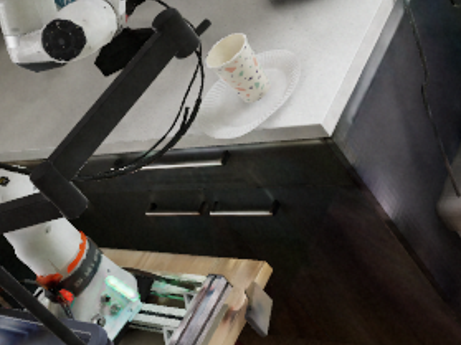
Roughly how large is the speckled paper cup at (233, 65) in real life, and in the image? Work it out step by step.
Actual size: about 13.2 cm
Opposite edges: (220, 39), (253, 102)
Size in pixels = sqrt((253 - 220)^2 + (102 - 39)^2) = 71 px
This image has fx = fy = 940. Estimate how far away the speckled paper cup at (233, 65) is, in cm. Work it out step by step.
Distance from the camera = focal length * actual size / size in pixels = 940 * 13.2 / 71 = 174.8 cm
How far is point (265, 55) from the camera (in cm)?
183.5
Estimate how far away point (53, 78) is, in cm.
240.8
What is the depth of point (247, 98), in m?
1.760
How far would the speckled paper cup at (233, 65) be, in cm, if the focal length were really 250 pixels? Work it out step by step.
Distance from the camera = focal length * actual size / size in pixels = 250 * 13.2 / 71 = 46.5 cm
